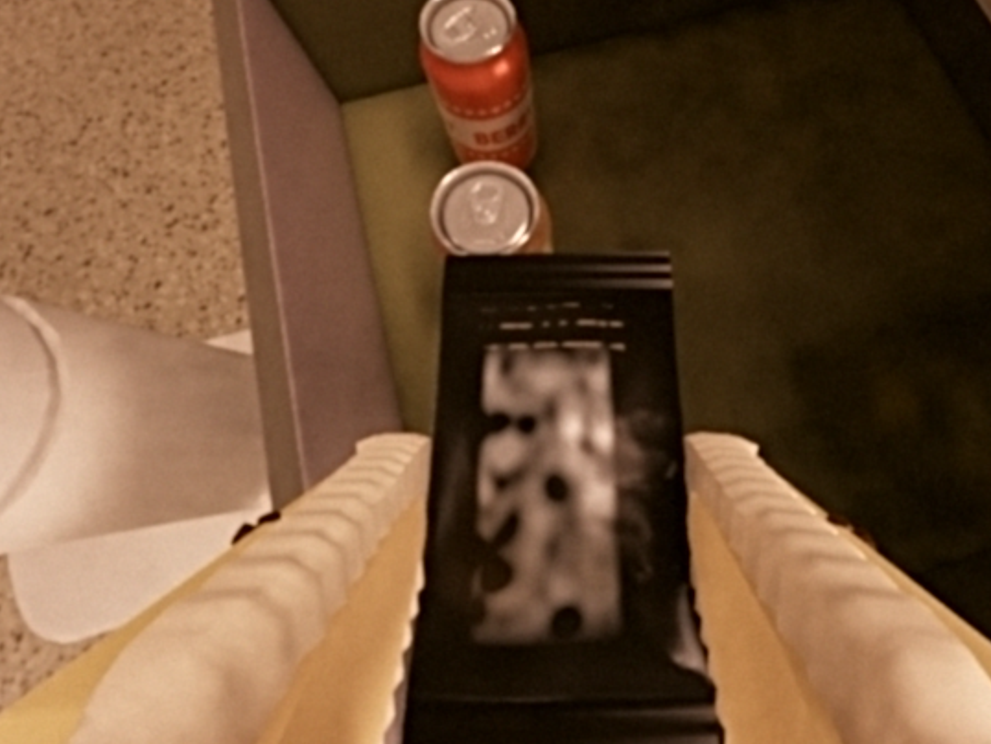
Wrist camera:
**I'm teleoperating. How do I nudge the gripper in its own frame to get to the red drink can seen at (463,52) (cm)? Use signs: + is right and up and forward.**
(-6, +16, +17)

